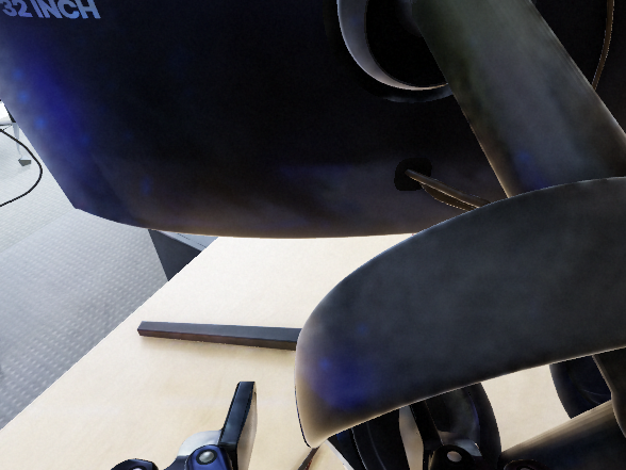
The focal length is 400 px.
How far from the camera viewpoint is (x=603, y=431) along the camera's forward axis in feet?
0.471

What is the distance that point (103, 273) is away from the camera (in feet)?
5.549

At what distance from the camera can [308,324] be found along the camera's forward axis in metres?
0.154

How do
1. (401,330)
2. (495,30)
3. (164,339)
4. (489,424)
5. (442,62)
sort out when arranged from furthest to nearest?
(164,339)
(489,424)
(442,62)
(495,30)
(401,330)

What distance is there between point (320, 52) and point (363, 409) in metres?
0.210

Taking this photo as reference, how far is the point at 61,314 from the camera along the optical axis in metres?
1.529

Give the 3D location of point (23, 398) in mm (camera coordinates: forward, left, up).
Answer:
(1275, 890, -501)

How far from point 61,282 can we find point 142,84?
167.7 centimetres

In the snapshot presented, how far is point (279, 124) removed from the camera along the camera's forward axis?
28.8 centimetres

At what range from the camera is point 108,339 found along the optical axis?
477mm

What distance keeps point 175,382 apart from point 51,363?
1.212 meters

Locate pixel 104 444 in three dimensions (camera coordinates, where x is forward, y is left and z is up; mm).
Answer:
(383, 193, -194)

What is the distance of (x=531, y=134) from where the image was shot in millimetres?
143

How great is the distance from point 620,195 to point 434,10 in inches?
4.68

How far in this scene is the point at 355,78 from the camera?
262 mm

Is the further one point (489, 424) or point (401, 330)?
point (489, 424)

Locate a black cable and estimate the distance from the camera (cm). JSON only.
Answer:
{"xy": [465, 197], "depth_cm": 25.0}

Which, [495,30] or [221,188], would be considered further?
[221,188]
